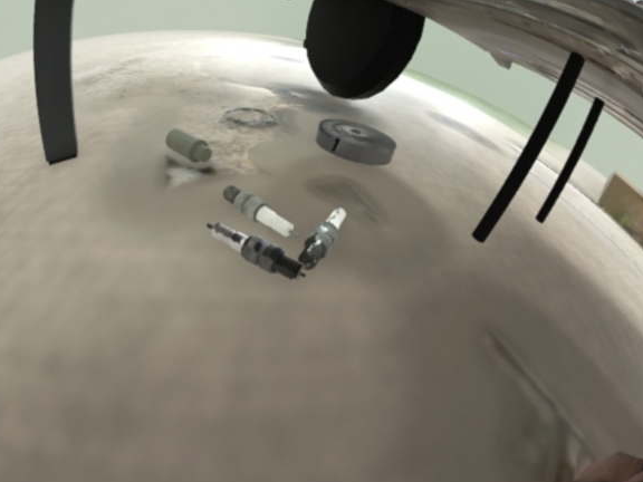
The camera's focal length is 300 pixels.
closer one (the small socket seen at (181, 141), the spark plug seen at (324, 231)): The spark plug.
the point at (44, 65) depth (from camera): 18 centimeters.
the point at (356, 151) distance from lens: 38 centimeters.
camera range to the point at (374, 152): 38 centimeters.
